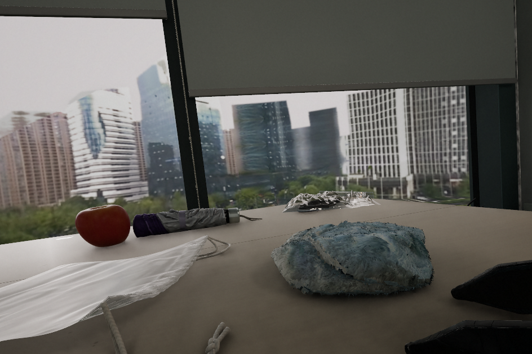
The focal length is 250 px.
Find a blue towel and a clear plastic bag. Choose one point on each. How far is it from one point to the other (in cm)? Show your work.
Blue towel: pixel (320, 258), depth: about 21.3 cm
Clear plastic bag: pixel (351, 201), depth: about 65.1 cm
Offset in the image plane: about 19.2 cm
Depth offset = 65.1 - 21.3 = 43.8 cm
Distance = sqrt(offset in the image plane^2 + depth offset^2) = sqrt(19.2^2 + 43.8^2) = 47.8 cm
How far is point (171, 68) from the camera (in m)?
0.958
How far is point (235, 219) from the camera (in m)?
0.584
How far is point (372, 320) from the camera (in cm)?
16.7
